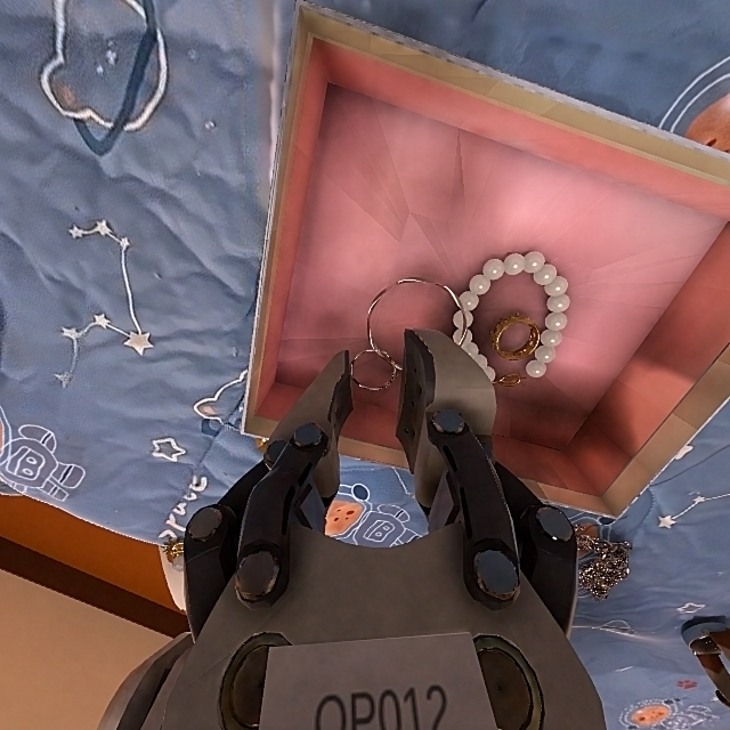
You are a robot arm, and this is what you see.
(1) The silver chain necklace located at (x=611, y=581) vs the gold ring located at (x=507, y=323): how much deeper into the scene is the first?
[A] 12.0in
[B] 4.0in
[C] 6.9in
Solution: B
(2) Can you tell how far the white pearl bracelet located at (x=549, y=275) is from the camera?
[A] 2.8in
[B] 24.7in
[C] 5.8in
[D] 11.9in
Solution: C
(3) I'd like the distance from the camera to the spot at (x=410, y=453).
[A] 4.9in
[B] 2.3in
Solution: A
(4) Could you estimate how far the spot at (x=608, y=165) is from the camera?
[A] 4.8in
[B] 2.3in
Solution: A
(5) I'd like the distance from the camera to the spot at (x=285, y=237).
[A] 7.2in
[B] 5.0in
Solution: B
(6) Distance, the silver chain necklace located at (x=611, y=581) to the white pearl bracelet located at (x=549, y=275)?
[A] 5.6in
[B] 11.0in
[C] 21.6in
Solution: B
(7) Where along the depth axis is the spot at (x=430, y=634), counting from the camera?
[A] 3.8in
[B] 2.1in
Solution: B
